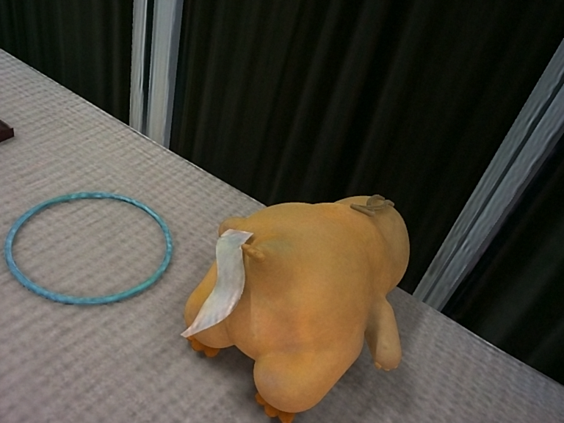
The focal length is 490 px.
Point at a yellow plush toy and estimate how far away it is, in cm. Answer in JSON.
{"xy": [341, 266], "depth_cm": 31.4}
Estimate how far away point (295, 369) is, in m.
0.305
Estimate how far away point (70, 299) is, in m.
0.363
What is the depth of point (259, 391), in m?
0.317
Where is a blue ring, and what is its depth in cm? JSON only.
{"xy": [9, 258], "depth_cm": 37.8}
